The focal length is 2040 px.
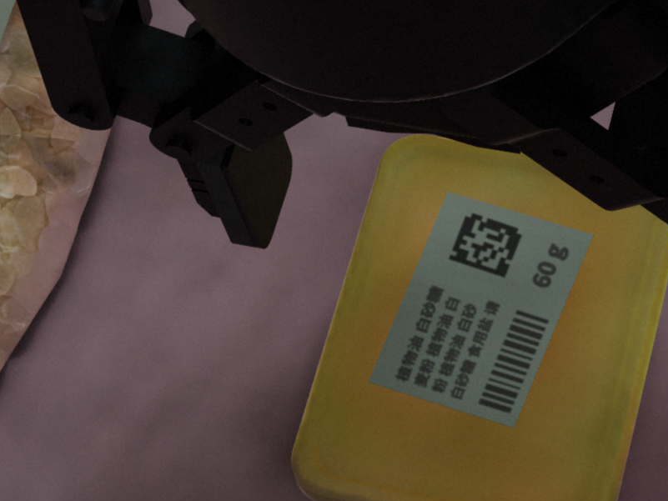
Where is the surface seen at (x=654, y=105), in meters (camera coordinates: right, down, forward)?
(0.054, -0.024, 0.342)

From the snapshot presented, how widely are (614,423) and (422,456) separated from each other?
41mm

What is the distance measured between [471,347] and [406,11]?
0.611 feet

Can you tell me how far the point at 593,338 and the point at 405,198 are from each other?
0.183 feet

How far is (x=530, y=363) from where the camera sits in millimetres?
444

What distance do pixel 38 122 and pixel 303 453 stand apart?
138mm

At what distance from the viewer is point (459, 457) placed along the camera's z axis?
436 mm

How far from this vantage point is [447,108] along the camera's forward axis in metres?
0.323

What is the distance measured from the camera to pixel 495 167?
1.534 ft

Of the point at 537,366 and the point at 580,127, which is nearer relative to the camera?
the point at 580,127

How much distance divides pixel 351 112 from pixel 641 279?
0.121 meters

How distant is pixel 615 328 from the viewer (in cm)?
44.4

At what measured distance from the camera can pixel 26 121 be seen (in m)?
0.531

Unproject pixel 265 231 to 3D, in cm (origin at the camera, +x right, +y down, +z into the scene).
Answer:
(-1.4, -0.4, 41.4)

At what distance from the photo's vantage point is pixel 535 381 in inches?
17.39

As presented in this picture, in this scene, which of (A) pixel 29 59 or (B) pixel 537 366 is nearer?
(B) pixel 537 366

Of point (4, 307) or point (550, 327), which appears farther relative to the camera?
point (4, 307)

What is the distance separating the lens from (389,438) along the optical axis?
0.441 m

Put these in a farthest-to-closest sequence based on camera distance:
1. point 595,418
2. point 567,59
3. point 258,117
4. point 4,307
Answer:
1. point 4,307
2. point 595,418
3. point 258,117
4. point 567,59

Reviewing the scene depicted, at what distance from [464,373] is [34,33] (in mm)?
137

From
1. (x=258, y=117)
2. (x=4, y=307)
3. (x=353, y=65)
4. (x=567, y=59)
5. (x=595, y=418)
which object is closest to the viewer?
(x=353, y=65)

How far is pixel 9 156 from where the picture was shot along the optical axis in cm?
52.4

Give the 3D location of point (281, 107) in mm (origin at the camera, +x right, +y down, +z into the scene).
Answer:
(-9, -24, 344)
